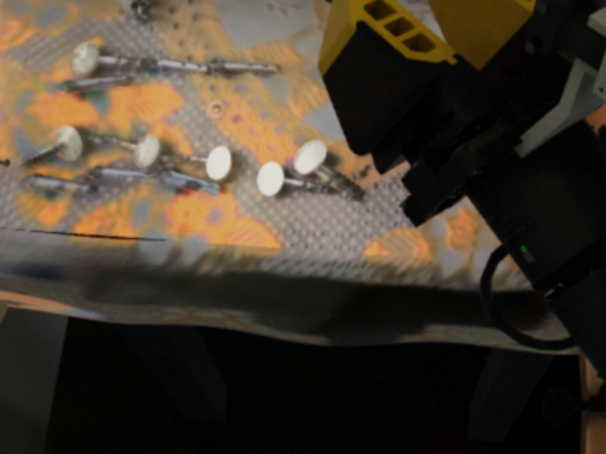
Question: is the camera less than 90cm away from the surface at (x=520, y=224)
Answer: Yes.

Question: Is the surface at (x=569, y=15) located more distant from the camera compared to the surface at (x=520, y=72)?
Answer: No.

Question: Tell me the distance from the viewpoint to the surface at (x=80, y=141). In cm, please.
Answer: Roughly 63.2cm from the viewpoint.

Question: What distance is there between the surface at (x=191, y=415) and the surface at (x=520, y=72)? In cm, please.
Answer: It comes to 85.4cm.

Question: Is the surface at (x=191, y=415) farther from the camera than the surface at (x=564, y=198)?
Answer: Yes.

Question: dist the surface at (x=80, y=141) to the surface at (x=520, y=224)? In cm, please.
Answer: ~30.1cm

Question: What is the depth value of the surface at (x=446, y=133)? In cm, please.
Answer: That's 40.2cm.

